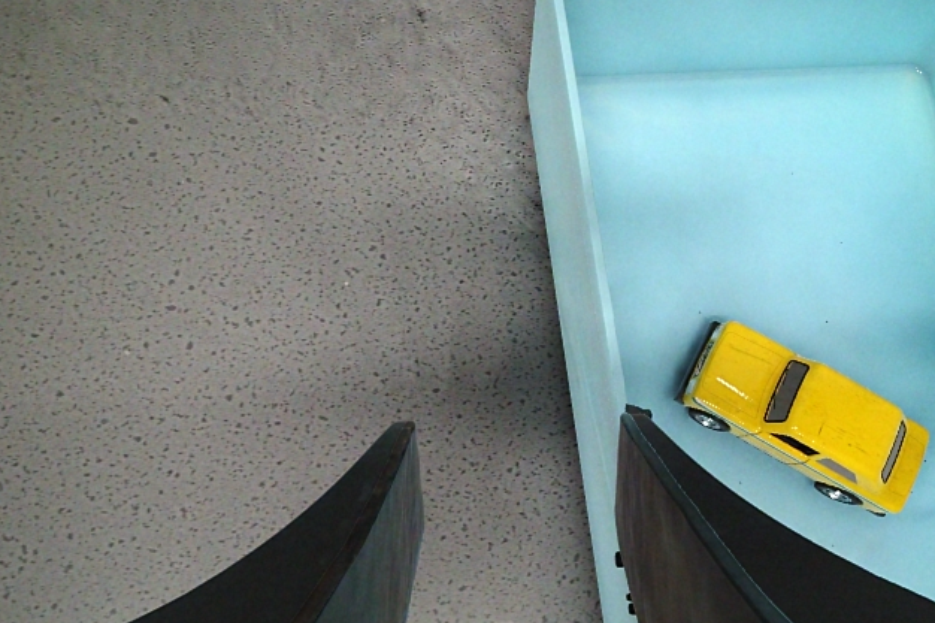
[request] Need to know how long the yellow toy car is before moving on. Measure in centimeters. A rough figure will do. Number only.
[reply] 10
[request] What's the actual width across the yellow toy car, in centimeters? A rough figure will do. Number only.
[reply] 5
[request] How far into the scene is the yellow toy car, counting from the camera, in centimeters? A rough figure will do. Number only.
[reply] 24
